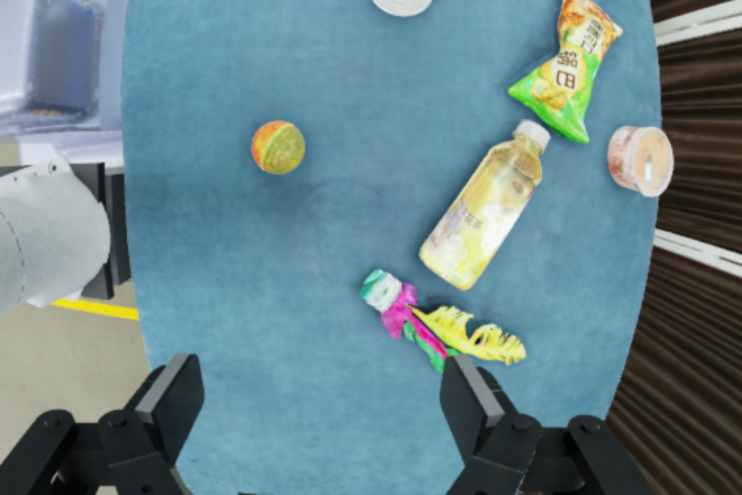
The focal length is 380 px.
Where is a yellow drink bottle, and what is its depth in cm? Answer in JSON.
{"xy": [477, 238], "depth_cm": 35.2}
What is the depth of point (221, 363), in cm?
43.7
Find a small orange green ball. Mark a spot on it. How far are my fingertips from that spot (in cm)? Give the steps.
Where the fingertips would meet: at (321, 372), depth: about 12.7 cm
Small orange green ball: at (287, 149), depth: about 34.7 cm
Ahead = object depth - fingertip depth = 34.7 - 12.7 = 22.0 cm
Right of the fingertips: about -3.7 cm
Down from the fingertips: about -11.6 cm
Straight-line distance = sqrt(ahead^2 + right^2 + down^2) = sqrt(22.0^2 + (-3.7)^2 + (-11.6)^2) = 25.1 cm
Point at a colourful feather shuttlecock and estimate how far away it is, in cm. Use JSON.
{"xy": [385, 301], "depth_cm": 38.7}
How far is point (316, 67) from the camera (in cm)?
38.2
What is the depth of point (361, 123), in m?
0.392
